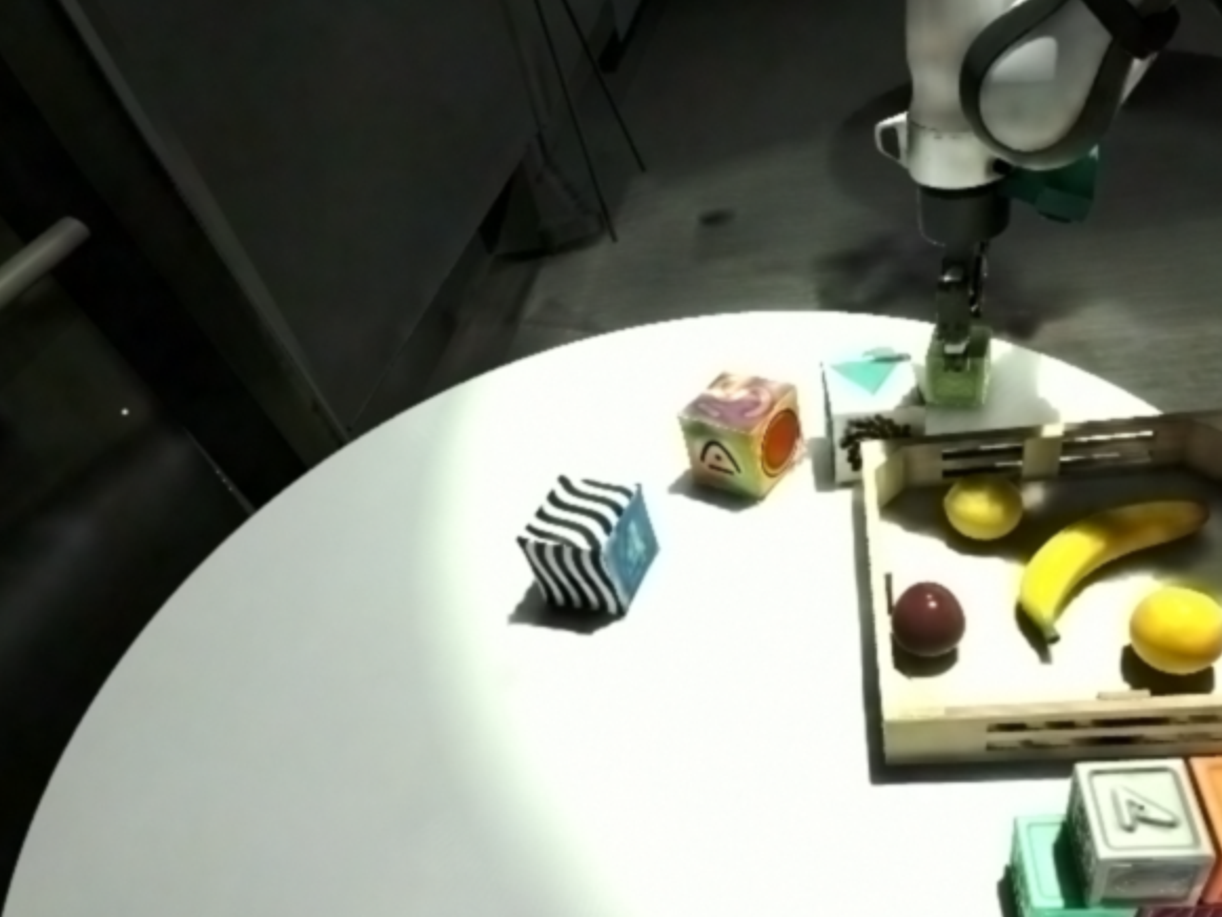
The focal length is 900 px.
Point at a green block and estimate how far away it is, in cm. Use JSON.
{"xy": [1052, 909], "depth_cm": 47.0}
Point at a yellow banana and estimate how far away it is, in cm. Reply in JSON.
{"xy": [1109, 535], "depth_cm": 66.2}
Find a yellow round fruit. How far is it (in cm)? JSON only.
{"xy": [1174, 636], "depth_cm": 57.1}
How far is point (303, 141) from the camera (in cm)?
166.3
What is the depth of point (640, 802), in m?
0.613
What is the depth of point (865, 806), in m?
0.584
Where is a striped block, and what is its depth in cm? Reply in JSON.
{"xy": [594, 531], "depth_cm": 69.7}
